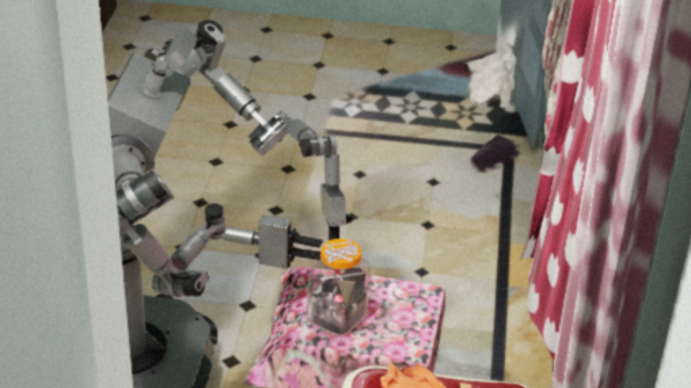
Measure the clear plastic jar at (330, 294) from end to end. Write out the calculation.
True size: about 17.4 cm
Opposite edges: (307, 293), (367, 298)
Size in the image = sqrt((367 - 307)^2 + (298 - 293)^2) = 60 px
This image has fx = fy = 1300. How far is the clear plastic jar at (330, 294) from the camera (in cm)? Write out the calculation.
Distance from the camera = focal length * true size / size in the image = 1300 * 17.4 / 60 = 377.0 cm
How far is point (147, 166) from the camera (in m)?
3.345
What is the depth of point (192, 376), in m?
3.921
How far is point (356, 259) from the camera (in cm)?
355.4
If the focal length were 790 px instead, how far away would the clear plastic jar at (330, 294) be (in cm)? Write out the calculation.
Distance from the camera = focal length * true size / size in the image = 790 * 17.4 / 60 = 229.1 cm
